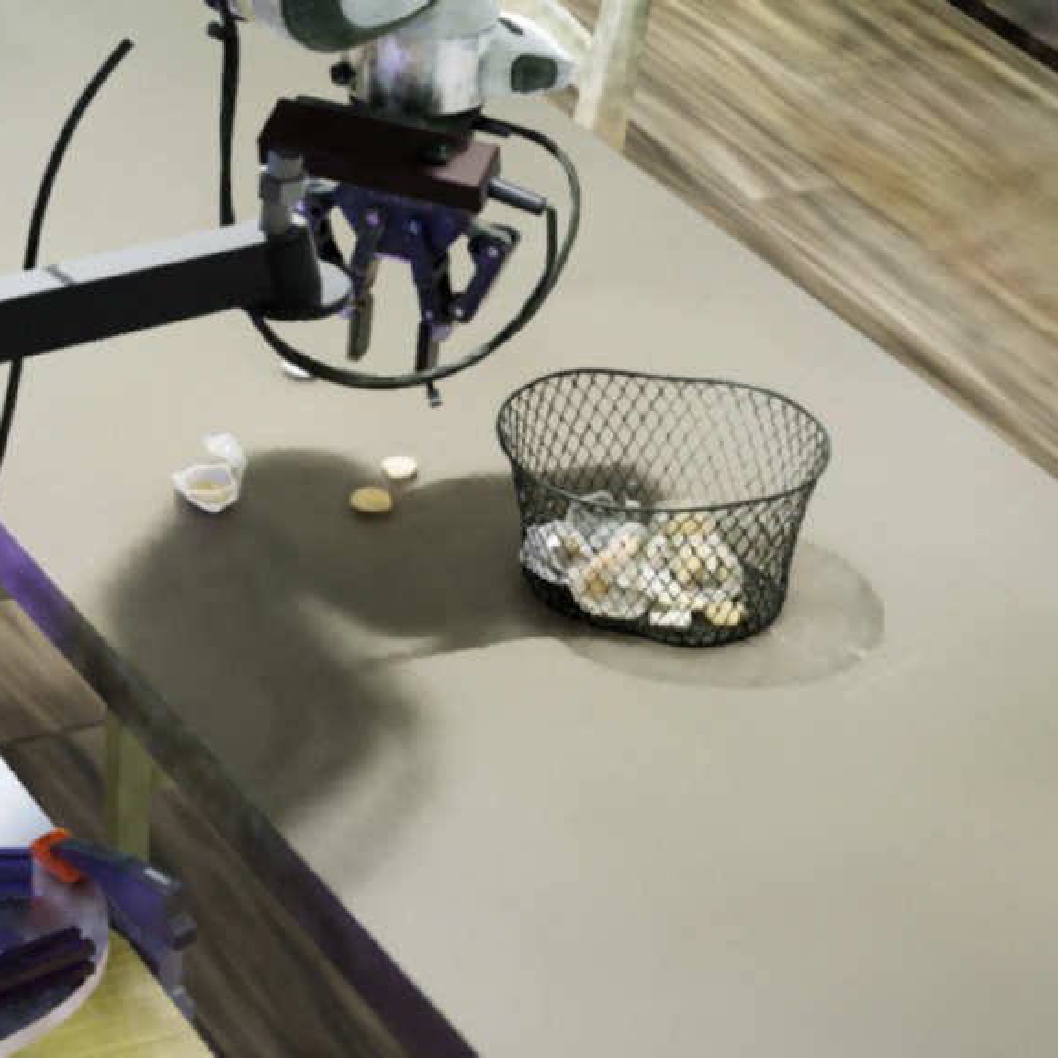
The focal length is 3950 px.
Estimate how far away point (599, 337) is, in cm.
264.1
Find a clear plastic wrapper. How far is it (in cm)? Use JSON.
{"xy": [228, 474], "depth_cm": 237.3}
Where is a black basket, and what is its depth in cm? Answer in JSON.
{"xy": [750, 630], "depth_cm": 231.5}
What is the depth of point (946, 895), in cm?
210.1
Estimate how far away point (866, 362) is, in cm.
264.0
